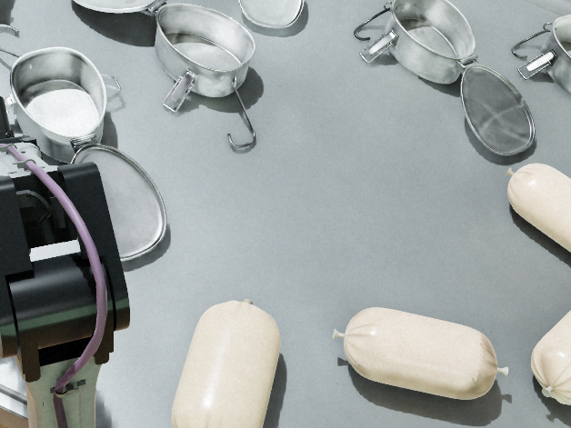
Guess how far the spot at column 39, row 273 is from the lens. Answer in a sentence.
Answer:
The depth is 66.1cm.
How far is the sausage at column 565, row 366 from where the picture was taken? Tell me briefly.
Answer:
116.2cm.
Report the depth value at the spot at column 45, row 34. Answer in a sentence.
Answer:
The camera is 140.2cm from the spot at column 45, row 34.
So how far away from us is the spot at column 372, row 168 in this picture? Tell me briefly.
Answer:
Maybe 137.7cm.
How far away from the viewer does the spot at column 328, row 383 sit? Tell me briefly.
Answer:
Close to 115.9cm.
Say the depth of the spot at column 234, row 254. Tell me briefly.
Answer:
Looks like 123.9cm.
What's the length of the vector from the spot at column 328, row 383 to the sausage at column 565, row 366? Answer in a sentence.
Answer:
I get 28.8cm.
